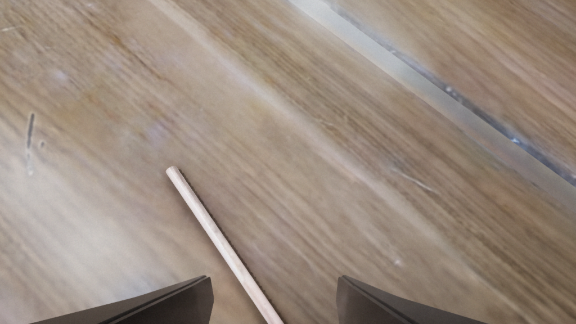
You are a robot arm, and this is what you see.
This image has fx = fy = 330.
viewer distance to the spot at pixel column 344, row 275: 10 centimeters
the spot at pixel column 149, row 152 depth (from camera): 19 centimeters
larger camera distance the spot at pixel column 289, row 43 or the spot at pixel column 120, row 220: The spot at pixel column 289, row 43
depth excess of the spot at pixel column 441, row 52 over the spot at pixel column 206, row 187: 5 centimeters
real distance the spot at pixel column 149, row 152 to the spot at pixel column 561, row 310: 25 centimeters
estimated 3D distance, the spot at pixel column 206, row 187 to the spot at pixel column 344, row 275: 11 centimeters
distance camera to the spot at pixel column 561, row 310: 18 centimeters
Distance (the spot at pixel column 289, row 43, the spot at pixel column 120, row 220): 15 centimeters
